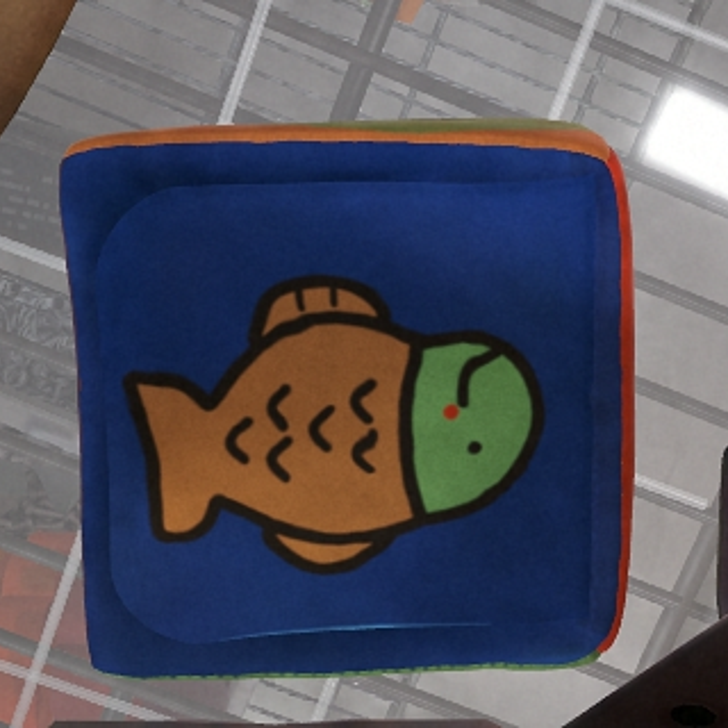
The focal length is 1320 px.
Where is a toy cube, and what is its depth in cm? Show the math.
Position in the image: (369, 390)
Endpoints: (77, 407), (634, 389)
Size in the image = sqrt((634 - 77)^2 + (407 - 389)^2) = 557 px
Physical size: about 7.7 cm
Depth = focal length * physical size / size in the image = 1320 * 7.7 / 557 = 18.2 cm
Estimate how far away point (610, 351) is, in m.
0.18
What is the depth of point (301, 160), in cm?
17.9
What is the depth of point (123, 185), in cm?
17.8
